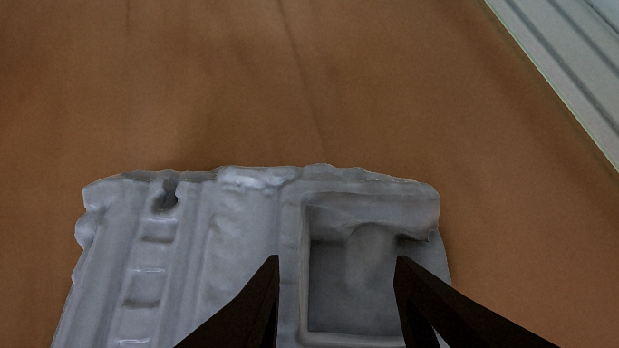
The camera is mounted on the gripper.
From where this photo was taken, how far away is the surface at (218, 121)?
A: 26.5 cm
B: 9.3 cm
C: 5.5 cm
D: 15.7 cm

A

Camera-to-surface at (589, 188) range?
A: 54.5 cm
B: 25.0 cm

B

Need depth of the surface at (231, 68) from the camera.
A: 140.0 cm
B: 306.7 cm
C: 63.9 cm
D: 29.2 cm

D

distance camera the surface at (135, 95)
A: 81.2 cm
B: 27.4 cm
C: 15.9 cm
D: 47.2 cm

B

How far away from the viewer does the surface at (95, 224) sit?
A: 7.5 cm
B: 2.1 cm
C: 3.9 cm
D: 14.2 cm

D

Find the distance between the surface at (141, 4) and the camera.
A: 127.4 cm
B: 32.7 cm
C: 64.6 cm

B

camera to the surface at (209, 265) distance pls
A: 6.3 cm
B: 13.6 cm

B

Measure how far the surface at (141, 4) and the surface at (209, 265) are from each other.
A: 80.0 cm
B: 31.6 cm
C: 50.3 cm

B

